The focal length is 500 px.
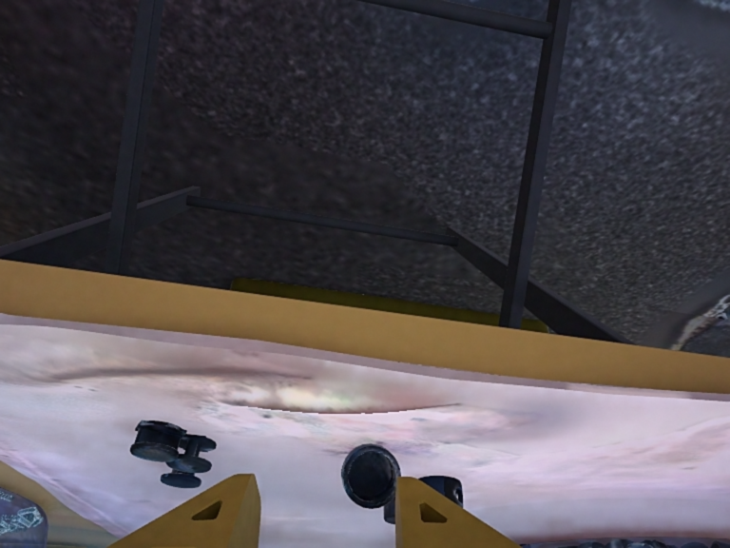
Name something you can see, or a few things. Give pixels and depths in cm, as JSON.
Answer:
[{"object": "black cylinder", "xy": [374, 482], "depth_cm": 14.6}, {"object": "black plastic component", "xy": [193, 463], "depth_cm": 14.5}]

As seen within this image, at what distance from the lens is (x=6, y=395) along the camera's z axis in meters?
0.131

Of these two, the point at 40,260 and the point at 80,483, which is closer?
the point at 80,483

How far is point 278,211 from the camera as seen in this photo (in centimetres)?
75.2

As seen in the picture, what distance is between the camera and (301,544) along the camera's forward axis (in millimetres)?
298

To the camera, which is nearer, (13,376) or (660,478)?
(13,376)

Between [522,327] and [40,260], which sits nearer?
[40,260]

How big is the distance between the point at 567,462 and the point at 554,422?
0.114 ft

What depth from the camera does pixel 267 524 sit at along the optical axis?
25.3cm

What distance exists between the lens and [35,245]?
35.1cm

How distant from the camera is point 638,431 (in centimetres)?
12.9

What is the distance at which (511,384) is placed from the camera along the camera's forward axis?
113 mm

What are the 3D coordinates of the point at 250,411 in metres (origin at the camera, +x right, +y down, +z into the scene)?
(-0.030, 0.036, 0.132)

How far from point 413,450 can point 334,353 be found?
0.059 m

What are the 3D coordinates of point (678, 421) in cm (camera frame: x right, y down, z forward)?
(7.7, 3.7, 12.4)

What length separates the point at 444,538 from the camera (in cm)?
8.6

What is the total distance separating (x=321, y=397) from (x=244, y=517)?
1.21 inches

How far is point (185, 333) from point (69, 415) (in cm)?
6.4
